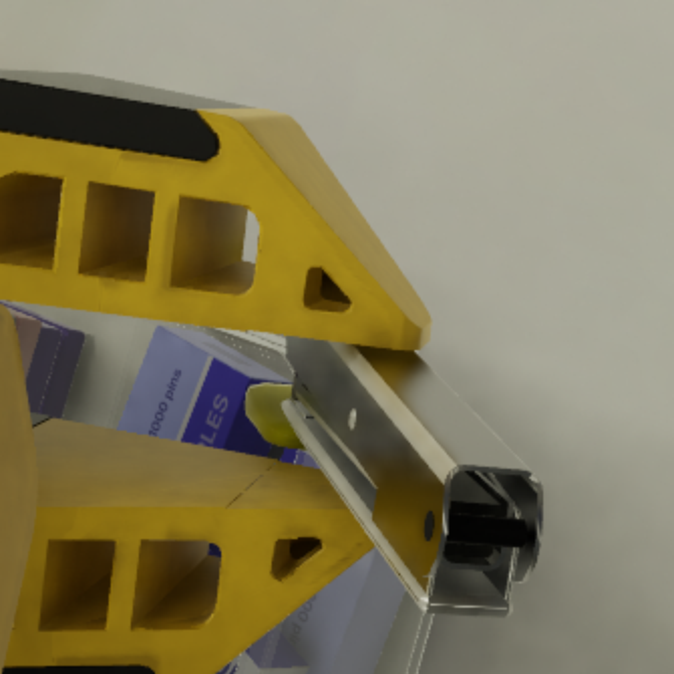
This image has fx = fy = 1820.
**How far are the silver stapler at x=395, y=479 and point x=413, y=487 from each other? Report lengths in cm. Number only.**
0.7

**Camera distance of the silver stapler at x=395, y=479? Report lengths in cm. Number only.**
20.0

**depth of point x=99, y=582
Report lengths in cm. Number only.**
24.4

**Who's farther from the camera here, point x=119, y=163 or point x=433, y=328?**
point x=433, y=328

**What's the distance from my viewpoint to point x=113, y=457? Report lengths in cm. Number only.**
24.9

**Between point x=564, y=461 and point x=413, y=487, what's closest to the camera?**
point x=413, y=487

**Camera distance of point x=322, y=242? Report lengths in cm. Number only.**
22.1

